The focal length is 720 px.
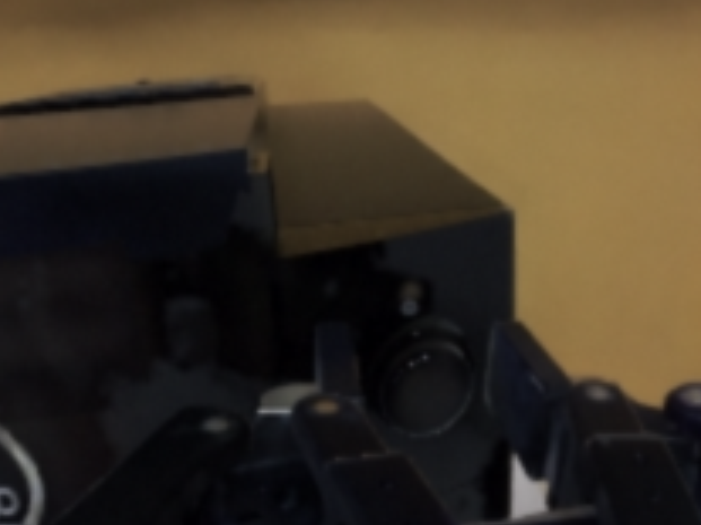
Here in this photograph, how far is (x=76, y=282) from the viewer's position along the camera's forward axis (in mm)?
140

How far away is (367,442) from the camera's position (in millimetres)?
110

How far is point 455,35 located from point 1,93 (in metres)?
0.43

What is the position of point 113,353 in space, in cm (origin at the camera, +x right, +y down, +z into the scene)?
(-5.0, 2.0, 14.7)

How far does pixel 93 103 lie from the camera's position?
0.32 meters

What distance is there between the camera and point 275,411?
128mm

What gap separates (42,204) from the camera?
13.4cm

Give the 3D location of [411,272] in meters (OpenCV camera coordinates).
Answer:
(0.015, 0.003, 0.174)

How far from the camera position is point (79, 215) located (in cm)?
13.7

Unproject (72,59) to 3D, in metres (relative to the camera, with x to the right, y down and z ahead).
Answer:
(-0.258, -0.183, 0.615)

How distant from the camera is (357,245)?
166mm

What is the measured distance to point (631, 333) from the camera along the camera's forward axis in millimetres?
746

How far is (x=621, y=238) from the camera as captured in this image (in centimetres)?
71.1
